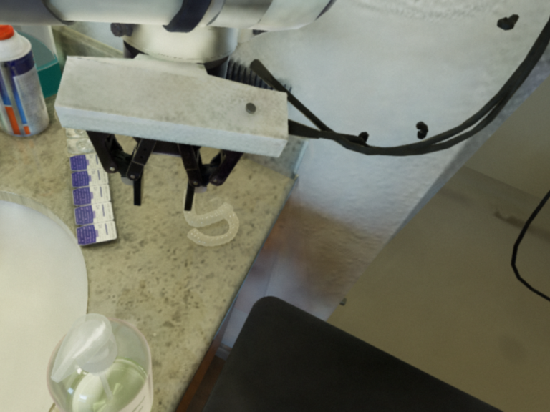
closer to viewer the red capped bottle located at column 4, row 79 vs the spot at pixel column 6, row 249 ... The red capped bottle located at column 4, row 79
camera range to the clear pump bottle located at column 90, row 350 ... 23.4 cm
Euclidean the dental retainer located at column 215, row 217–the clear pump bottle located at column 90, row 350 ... 29.8 cm
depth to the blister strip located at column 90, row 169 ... 52.7 cm
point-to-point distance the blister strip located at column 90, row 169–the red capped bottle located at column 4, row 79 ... 14.4 cm
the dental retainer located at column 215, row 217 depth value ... 52.1 cm
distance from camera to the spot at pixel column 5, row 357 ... 48.8 cm
